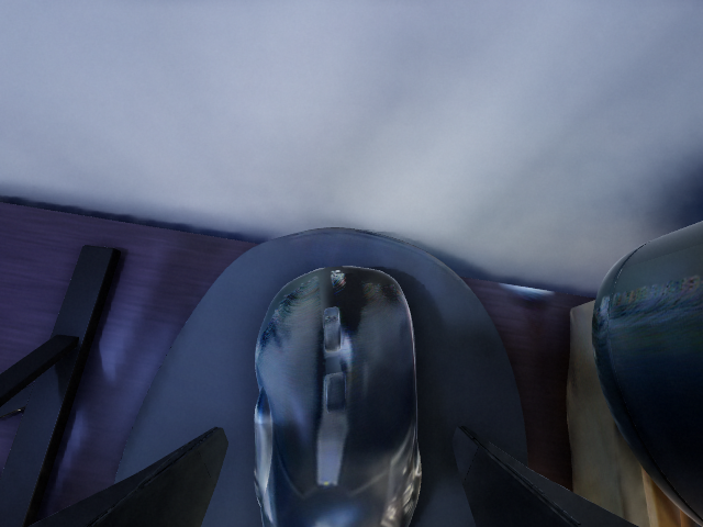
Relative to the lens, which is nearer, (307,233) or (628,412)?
(628,412)

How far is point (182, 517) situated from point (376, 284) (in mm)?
98

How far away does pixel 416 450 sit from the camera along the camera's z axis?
0.373 feet

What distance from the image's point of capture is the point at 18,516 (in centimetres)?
12.9

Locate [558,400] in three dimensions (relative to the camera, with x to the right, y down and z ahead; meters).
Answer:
(0.098, 0.065, 0.147)

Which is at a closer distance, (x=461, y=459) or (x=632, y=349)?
(x=632, y=349)

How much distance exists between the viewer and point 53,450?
13.8cm

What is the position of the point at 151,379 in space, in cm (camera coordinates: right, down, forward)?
(-9.7, 5.6, 14.9)

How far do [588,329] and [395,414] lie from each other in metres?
0.091

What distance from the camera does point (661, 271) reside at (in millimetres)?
85

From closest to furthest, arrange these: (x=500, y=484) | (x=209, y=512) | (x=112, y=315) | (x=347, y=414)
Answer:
1. (x=500, y=484)
2. (x=347, y=414)
3. (x=209, y=512)
4. (x=112, y=315)

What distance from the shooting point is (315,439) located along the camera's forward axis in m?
0.105

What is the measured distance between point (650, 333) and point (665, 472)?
0.130ft

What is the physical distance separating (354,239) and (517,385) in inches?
4.23

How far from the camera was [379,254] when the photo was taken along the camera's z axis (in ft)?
0.533

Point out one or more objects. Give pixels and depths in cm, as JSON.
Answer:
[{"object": "black laptop stand", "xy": [59, 361], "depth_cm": 14.5}, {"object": "computer mouse", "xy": [330, 449], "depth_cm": 10.3}]

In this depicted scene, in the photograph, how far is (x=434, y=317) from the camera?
0.154m

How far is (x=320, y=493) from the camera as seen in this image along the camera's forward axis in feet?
0.340
